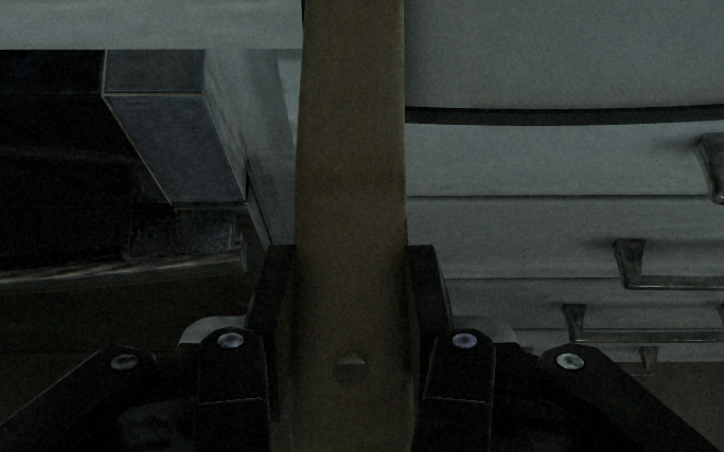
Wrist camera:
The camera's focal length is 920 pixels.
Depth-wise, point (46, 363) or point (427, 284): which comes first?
point (427, 284)
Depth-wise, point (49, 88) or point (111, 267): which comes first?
point (49, 88)
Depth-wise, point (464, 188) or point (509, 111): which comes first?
point (509, 111)
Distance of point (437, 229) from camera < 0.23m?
no
